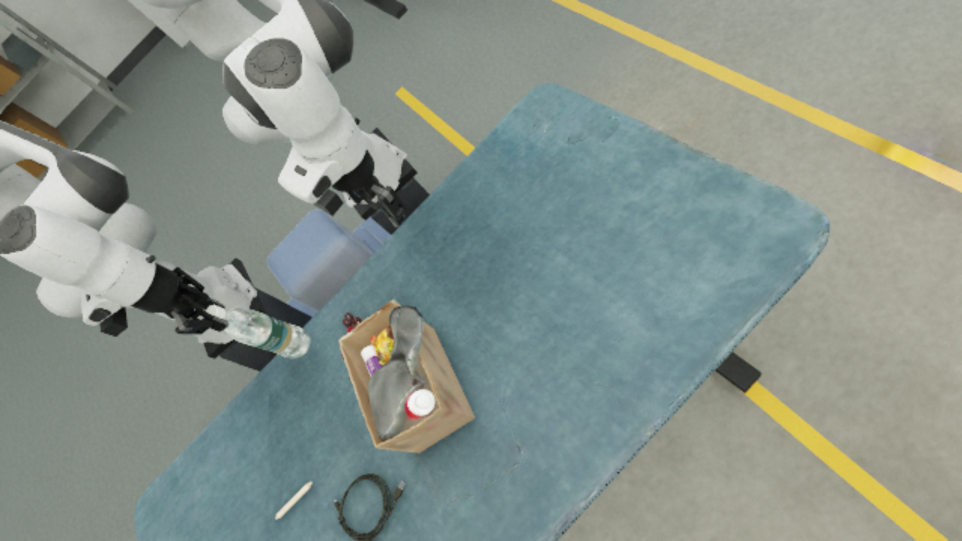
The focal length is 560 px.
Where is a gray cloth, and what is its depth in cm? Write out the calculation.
Pixel: (390, 382)
Endpoints: (379, 438), (419, 312)
Span in the image = √((419 − 379)² + (438 − 312)²) = 132 px
Physical span ≈ 21.8 cm
Distance = focal length × physical span ÷ span in the image = 560 × 21.8 ÷ 132 = 92.5 cm
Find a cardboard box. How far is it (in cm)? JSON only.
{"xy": [429, 433], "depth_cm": 96.4}
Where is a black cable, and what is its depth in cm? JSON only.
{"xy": [397, 492], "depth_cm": 101.7}
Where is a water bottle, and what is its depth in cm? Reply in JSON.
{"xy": [239, 322], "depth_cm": 101.3}
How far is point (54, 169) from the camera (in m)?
0.812
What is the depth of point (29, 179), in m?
1.068
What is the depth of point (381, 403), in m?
0.946
